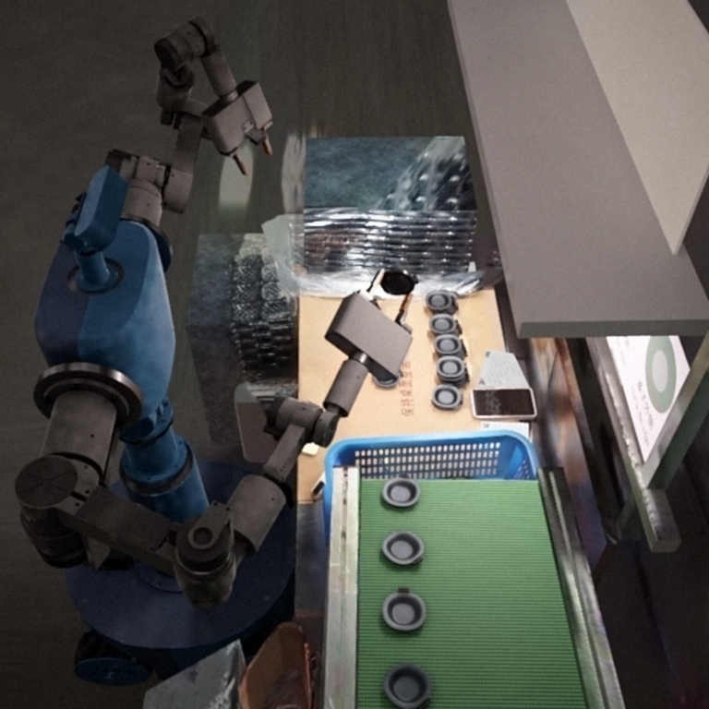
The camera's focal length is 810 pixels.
Between the white paper label seen at (510, 372) and the phone seen at (521, 405), the distance is 10 centimetres.
Between the dark round dish seen at (389, 285) and the blue plastic basket seen at (510, 439), the distance is 40 centimetres.
Between the point at (85, 262) and the point at (74, 597), the distance is 101 centimetres.
Between the point at (281, 707) and the point at (368, 379), the distance is 73 centimetres.
Between the point at (692, 334) and the point at (216, 674), the distance is 106 centimetres.
The white paper label seen at (510, 372) lies at roughly 180 centimetres from the camera.
The range from the camera to the dark round dish seen at (389, 285) is 140 centimetres.
Seen from the camera, of the point at (692, 334) and the blue plastic basket seen at (510, 439) the further one is the blue plastic basket seen at (510, 439).
